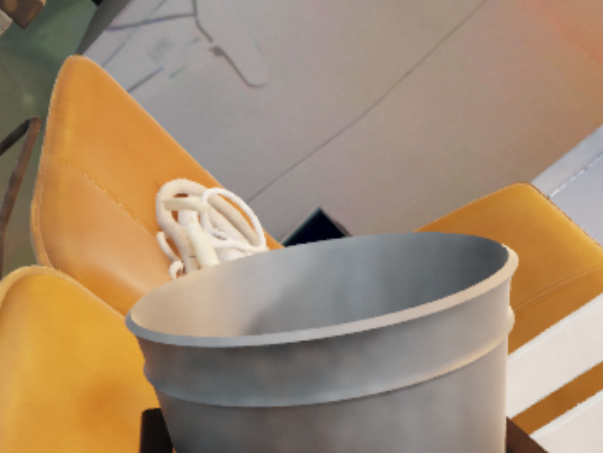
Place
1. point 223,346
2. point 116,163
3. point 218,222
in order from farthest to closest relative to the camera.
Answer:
1. point 218,222
2. point 116,163
3. point 223,346

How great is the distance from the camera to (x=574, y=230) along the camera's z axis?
76.9cm

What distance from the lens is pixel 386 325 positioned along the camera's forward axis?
0.339 feet

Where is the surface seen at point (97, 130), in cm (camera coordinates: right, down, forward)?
(-18.6, -8.8, 60.6)

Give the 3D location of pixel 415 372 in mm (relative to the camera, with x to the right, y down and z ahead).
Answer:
(17, 23, 109)

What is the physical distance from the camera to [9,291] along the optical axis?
27.8 centimetres

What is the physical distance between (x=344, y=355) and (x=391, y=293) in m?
0.07

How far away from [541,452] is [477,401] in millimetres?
28

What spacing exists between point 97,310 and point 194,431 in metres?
0.19

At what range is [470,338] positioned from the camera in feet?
0.37

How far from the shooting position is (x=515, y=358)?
357 mm

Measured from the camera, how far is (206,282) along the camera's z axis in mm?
166

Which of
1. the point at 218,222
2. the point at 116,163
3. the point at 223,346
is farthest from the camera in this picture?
the point at 218,222

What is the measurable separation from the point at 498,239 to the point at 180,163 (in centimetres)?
36.2

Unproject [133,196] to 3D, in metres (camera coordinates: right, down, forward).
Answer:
(-0.147, -0.027, 0.584)

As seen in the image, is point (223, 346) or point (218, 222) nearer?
point (223, 346)

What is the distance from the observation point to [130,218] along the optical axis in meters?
0.54

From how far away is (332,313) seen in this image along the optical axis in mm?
176

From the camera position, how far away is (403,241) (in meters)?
0.17

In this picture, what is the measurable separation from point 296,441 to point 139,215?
479mm

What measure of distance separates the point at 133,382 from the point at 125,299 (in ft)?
0.22
